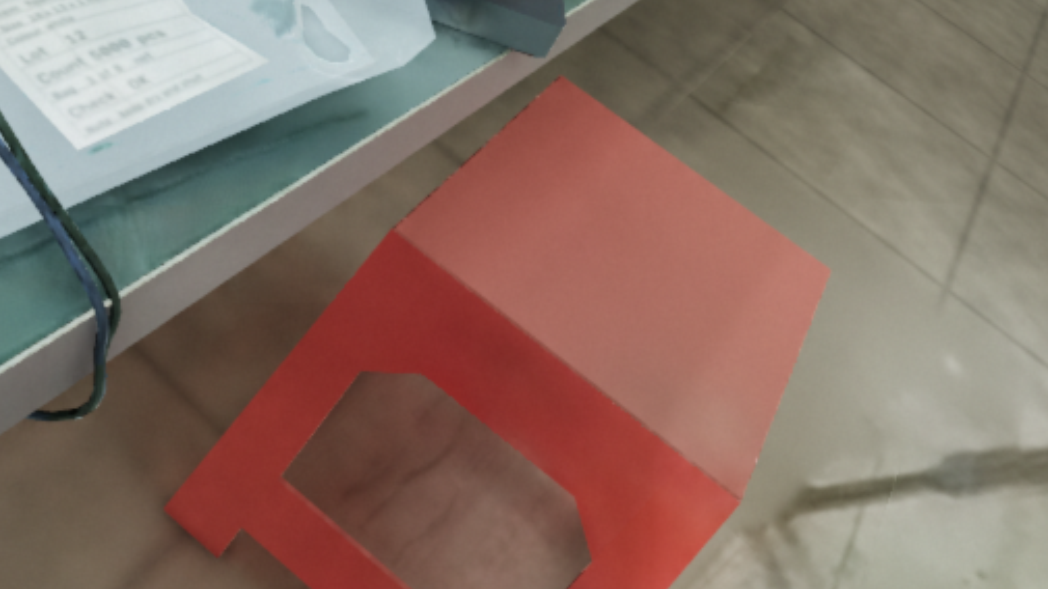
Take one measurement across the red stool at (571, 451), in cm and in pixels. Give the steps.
True span ≈ 30.9 cm
Endpoints: (354, 275), (697, 554)
Span in pixels = √((697 - 354)² + (554 - 275)²) = 442 px
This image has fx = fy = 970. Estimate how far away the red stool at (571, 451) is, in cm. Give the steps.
Depth = focal length × true span / span in pixels = 970 × 30.9 / 442 = 67.8 cm
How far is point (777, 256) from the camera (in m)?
0.832
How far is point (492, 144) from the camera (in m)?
0.791
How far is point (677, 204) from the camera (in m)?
0.829
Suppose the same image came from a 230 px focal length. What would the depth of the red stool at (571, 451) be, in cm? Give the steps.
Depth = focal length × true span / span in pixels = 230 × 30.9 / 442 = 16.1 cm
